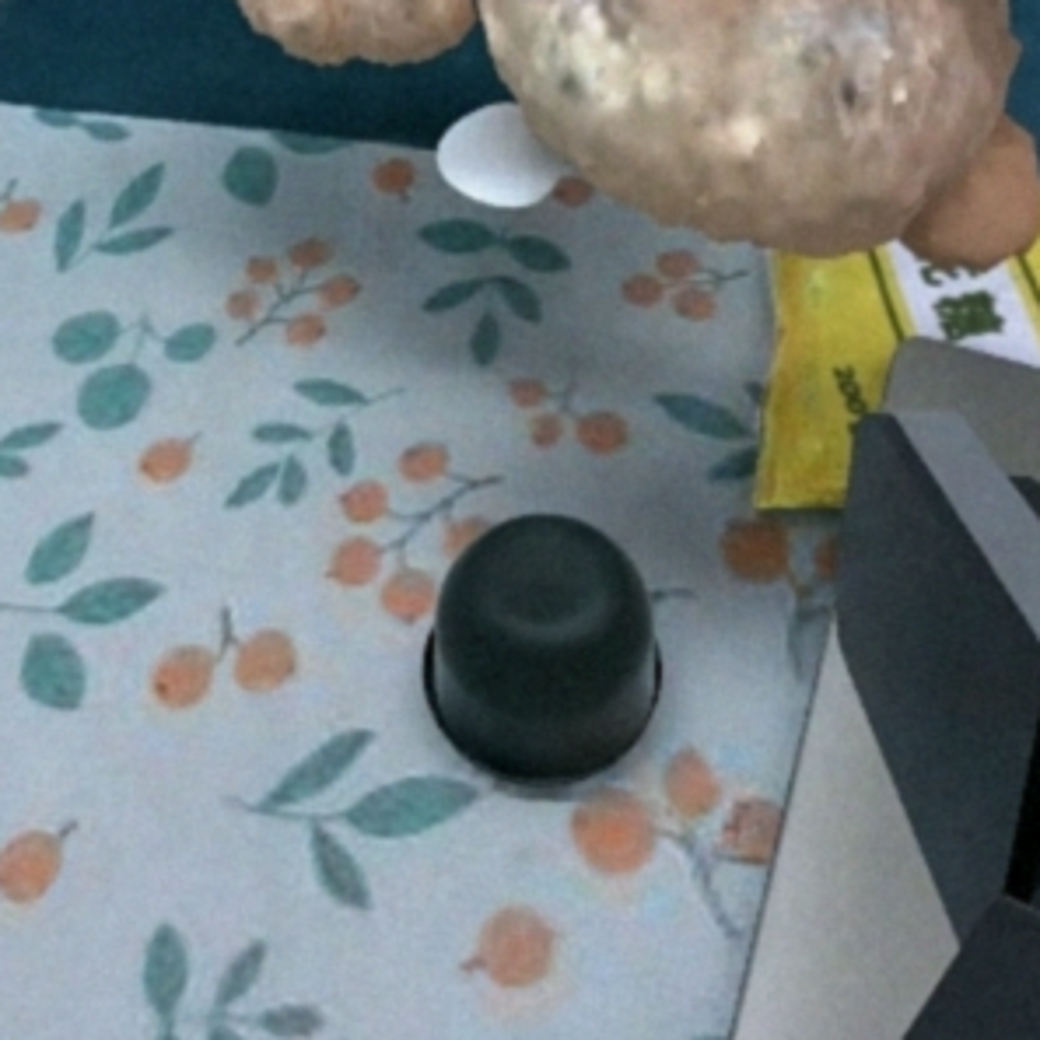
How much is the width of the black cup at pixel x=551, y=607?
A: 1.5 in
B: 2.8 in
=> B
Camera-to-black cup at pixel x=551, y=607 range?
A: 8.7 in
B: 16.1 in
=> B
